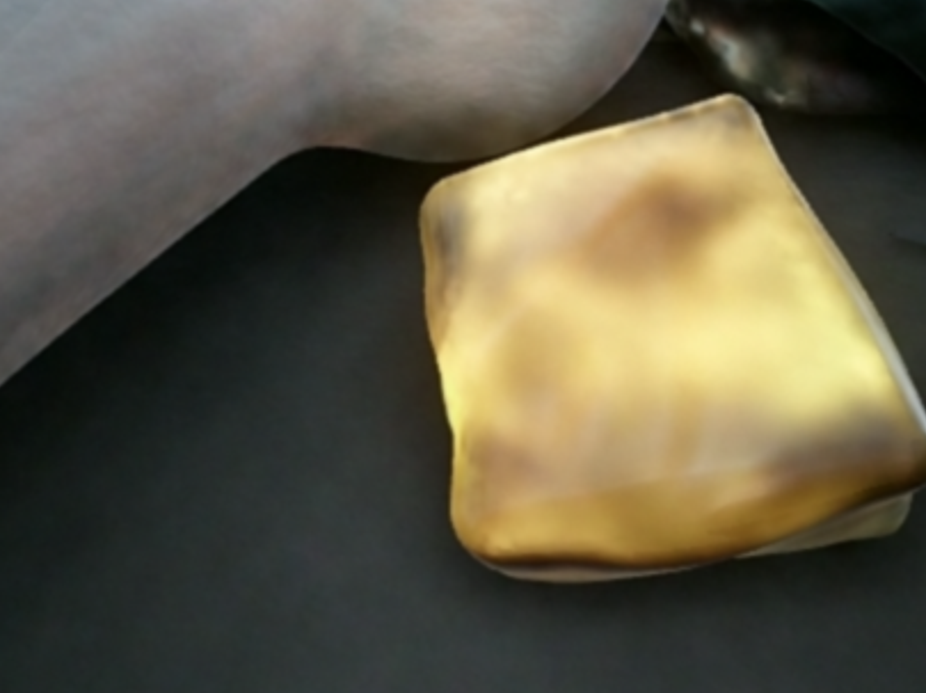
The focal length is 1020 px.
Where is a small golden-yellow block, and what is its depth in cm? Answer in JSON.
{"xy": [584, 373], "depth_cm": 11.6}
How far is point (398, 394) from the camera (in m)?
0.162
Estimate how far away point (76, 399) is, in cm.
17.2
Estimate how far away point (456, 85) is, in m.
0.159
